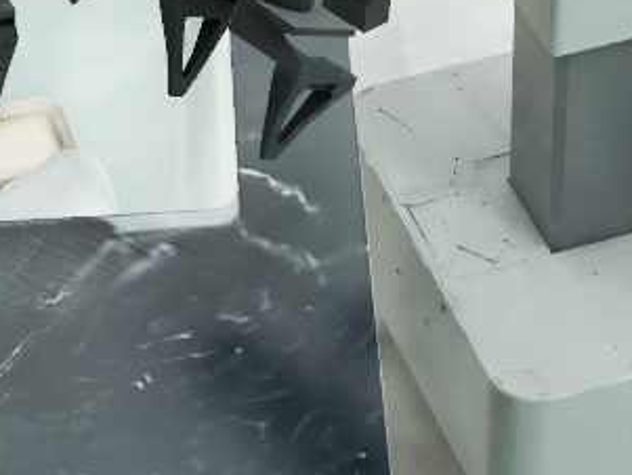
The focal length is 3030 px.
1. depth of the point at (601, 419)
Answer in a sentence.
By my estimate, the point at (601, 419) is 2.93 m from the camera.
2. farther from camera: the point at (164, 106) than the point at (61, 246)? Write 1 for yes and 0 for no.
1
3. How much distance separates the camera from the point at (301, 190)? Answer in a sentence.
By my estimate, the point at (301, 190) is 2.19 m from the camera.
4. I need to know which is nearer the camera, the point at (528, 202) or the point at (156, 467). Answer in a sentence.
Comparing how far the point at (528, 202) and the point at (156, 467) are from the camera, the nearer is the point at (156, 467).
